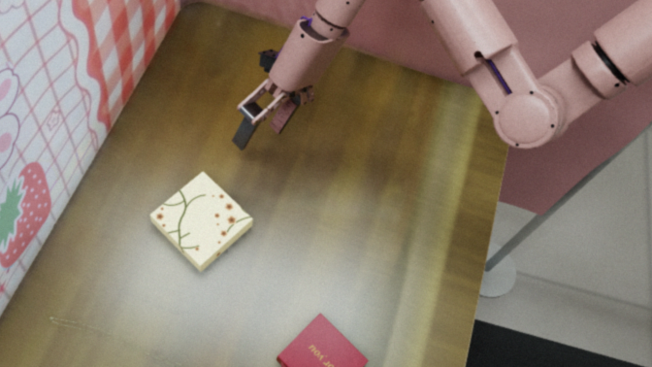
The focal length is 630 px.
Given the point at (191,357) and the point at (252,52), return the one farther from the camera.
=> The point at (252,52) sits farther back.
Which object has the greater depth, the point at (311,107) or the point at (584,205)?
=> The point at (584,205) is the farther one.
Please give distance of the point at (311,107) from the point at (584,205). (in centimeters)
=> approx 117.3 cm
